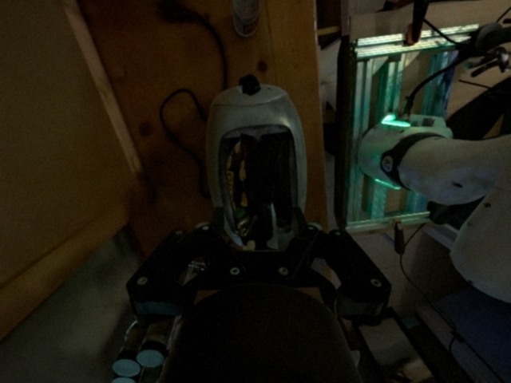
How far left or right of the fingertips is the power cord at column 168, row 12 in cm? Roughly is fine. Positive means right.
-15

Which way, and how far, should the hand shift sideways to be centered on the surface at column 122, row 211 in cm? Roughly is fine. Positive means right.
-24

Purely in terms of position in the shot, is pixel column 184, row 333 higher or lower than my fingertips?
lower

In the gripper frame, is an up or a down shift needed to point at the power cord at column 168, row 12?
up

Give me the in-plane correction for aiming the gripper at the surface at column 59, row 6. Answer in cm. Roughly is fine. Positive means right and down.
-29, -23

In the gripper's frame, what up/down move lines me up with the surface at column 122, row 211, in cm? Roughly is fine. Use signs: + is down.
8

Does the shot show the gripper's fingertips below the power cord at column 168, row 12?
yes

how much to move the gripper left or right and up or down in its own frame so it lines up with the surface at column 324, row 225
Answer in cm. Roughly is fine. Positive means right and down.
17, 18

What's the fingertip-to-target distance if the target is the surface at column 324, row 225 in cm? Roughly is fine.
37

